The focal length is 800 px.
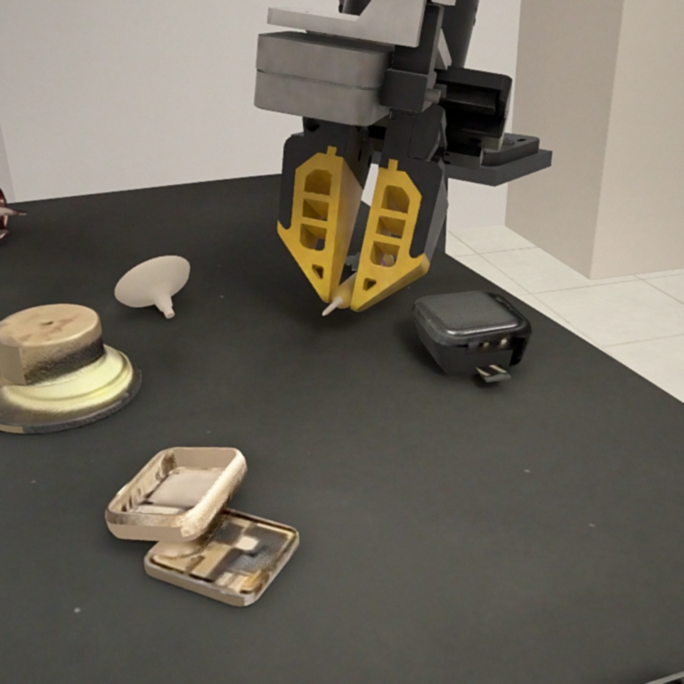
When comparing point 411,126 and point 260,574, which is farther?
point 411,126

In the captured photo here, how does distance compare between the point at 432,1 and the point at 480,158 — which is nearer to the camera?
the point at 432,1

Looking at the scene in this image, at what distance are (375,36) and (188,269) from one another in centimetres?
17.4

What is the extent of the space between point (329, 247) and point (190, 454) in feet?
0.375

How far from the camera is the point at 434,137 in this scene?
1.022ft

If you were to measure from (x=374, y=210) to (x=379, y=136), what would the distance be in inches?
2.03

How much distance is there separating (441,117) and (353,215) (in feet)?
0.226

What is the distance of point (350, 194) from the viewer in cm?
34.9

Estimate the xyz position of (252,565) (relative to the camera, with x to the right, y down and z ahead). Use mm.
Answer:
(-25, 62, 222)

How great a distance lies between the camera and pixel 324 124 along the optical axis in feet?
1.058

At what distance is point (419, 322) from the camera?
336 mm

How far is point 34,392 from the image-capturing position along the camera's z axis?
0.973ft

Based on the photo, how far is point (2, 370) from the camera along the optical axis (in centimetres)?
30.4

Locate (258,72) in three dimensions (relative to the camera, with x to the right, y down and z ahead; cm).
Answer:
(-2.7, -8.8, 26.2)

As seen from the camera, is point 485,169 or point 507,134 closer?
point 485,169

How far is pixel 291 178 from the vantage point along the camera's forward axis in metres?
0.329

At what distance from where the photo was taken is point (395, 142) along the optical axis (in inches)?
12.36

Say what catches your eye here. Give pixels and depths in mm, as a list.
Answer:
- beige smartwatch case (157, 504): 245 mm
- black smartwatch (447, 322): 324 mm
- round beige cylinder (52, 354): 295 mm
- white suction cup (144, 283): 378 mm
